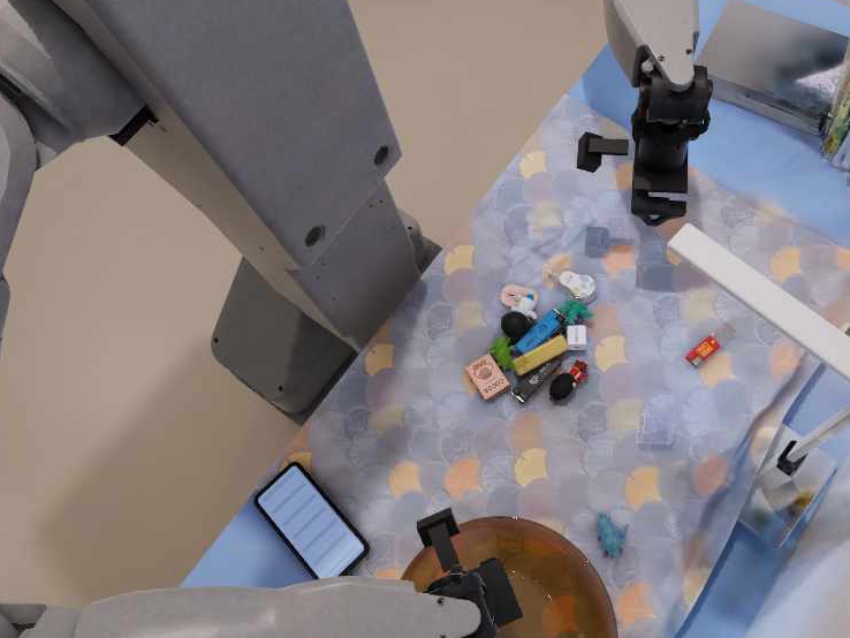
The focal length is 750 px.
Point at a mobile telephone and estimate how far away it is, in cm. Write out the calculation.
Location: (308, 526)
Edges: (271, 479), (350, 571)
Size in pixels = √((350 - 271)² + (571 - 479)²) = 121 px
Physical size ≈ 16.5 cm
Distance = focal length · physical size / size in pixels = 750 · 16.5 / 121 = 102.3 cm
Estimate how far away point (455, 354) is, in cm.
107.0
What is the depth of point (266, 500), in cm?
100.9
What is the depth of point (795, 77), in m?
1.123
